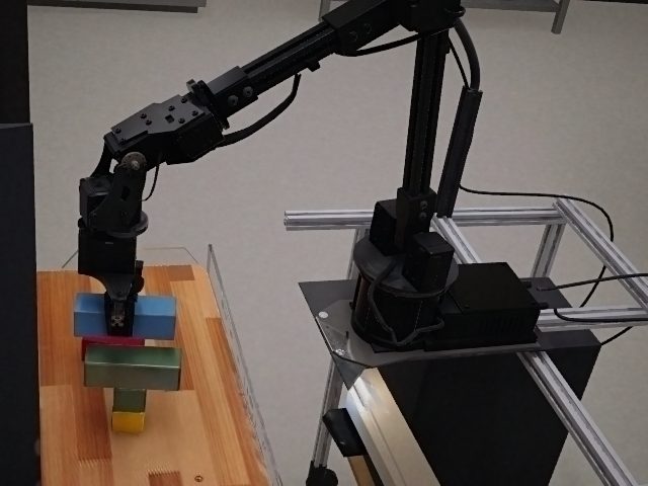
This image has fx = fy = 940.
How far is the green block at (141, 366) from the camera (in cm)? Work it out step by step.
True size ≈ 8.7 cm
Opposite edges: (84, 364), (181, 369)
Size in pixels = √((181 − 84)² + (369 − 364)²) = 97 px
Distance from the camera = focal length × true size / size in pixels = 940 × 8.7 / 97 = 84.3 cm
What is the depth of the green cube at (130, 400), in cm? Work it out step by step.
True size ≈ 2.9 cm
Opposite edges: (113, 399), (145, 401)
Size in pixels = √((145 − 113)² + (401 − 399)²) = 32 px
Distance from the camera = focal length × true size / size in pixels = 940 × 2.9 / 32 = 85.2 cm
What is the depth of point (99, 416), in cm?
91.4
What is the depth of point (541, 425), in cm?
130.8
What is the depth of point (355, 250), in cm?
98.3
